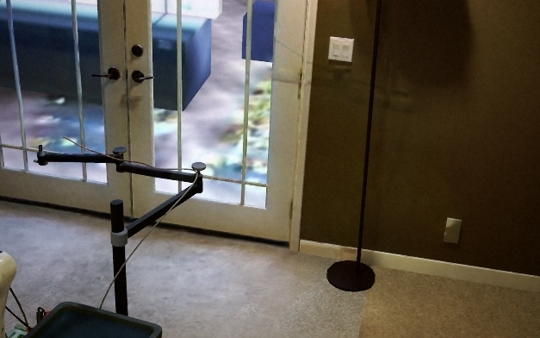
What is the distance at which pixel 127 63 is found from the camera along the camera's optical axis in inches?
160.94

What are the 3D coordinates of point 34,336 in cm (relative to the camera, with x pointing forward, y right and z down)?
(225.1, -65.3, 46.5)

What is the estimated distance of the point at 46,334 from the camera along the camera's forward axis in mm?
2270

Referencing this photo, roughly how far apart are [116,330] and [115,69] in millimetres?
2054

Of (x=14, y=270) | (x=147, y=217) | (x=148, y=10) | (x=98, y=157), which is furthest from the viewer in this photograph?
(x=148, y=10)

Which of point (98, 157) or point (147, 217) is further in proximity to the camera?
point (98, 157)

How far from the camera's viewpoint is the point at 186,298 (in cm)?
394.5

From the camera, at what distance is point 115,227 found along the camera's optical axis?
2.370m

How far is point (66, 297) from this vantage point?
3.905 m

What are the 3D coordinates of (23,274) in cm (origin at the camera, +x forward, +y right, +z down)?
(405.0, -123.1, 52.7)

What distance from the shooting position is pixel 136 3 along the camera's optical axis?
3899mm

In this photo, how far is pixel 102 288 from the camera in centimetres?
398.3

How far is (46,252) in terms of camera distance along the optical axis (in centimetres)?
422.7

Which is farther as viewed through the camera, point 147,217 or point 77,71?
point 77,71

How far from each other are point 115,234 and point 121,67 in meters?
1.868

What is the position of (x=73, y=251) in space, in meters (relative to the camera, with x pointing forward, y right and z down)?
(4.245, -1.029, 0.431)

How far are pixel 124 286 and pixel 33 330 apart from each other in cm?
32.1

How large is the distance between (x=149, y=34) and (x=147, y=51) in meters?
0.091

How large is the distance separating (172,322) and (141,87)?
1188 millimetres

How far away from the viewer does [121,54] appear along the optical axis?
4046mm

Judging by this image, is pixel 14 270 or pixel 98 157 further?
pixel 98 157

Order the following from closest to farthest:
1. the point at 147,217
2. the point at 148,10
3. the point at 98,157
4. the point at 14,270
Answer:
the point at 14,270 → the point at 147,217 → the point at 98,157 → the point at 148,10

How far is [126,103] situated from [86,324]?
6.638 feet
